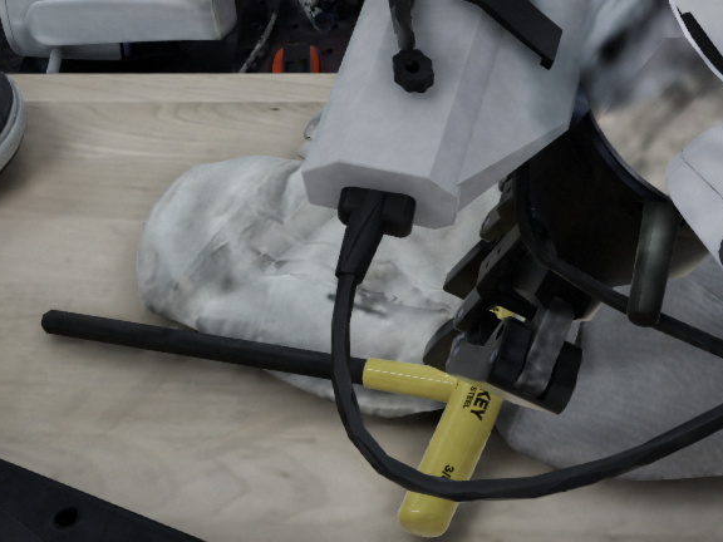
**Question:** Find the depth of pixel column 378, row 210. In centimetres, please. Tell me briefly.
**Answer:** Somewhere near 37.5 cm.

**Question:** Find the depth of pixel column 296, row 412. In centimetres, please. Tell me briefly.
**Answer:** Somewhere near 64.0 cm.

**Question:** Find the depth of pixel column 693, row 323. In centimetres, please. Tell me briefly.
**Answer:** Somewhere near 59.0 cm.

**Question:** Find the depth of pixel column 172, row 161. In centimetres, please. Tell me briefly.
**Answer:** Somewhere near 75.1 cm.

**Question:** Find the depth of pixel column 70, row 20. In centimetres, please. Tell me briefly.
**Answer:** Somewhere near 92.7 cm.

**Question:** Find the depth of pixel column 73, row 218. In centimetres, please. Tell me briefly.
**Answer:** Somewhere near 72.8 cm.

